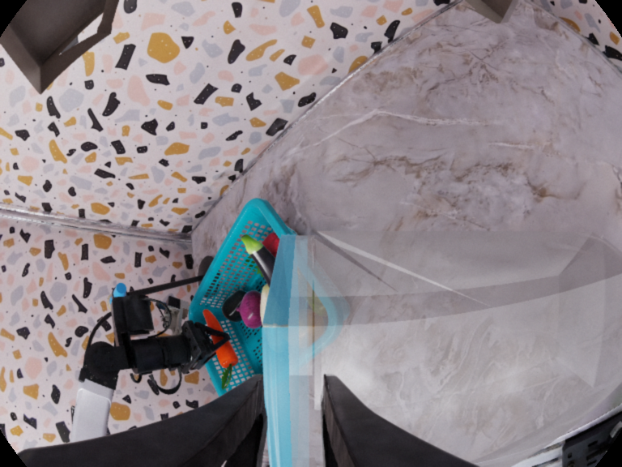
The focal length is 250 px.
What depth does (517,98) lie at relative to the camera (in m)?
0.243

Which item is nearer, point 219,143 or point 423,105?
point 423,105

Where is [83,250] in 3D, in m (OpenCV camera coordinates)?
(-0.676, 0.052, 0.536)

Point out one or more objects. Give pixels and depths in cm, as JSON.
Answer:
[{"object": "orange carrot", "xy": [227, 356], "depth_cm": 42.1}, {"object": "dark eggplant", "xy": [265, 259], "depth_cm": 39.2}, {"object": "purple onion", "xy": [252, 307], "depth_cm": 44.1}]

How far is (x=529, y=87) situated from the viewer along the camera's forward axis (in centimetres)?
22.8

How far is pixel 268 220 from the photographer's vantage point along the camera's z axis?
0.371 meters

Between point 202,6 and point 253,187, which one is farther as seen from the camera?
point 253,187

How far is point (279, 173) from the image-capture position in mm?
538

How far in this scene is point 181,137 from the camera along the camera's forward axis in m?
0.492

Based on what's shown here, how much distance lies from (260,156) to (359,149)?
0.299 metres

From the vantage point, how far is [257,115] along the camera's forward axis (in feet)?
1.705

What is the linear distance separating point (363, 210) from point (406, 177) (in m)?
0.086

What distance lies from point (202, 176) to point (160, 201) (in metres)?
0.155

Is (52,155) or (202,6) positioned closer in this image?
(202,6)

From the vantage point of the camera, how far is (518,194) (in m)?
0.245

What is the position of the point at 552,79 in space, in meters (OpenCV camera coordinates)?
(0.358, -0.229, 0.200)

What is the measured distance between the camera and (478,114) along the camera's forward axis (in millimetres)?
285

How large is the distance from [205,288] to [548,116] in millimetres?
674
